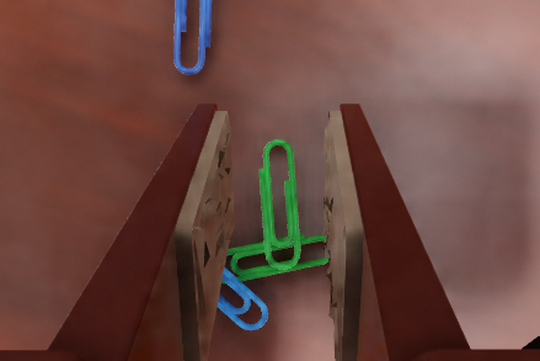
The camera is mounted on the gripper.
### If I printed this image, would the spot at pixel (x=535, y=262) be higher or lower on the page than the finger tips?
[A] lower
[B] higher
A

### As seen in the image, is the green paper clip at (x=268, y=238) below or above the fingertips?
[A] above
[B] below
B

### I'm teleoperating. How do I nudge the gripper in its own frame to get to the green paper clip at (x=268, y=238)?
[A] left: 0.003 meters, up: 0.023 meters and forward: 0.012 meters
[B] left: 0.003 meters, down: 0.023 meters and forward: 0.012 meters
B

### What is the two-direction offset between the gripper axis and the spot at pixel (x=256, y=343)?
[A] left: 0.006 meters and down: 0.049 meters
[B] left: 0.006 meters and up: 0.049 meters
A

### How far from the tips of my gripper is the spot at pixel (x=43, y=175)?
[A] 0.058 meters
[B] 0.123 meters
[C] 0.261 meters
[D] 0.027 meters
A

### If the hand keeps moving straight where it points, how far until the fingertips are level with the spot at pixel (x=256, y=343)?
0.009 meters

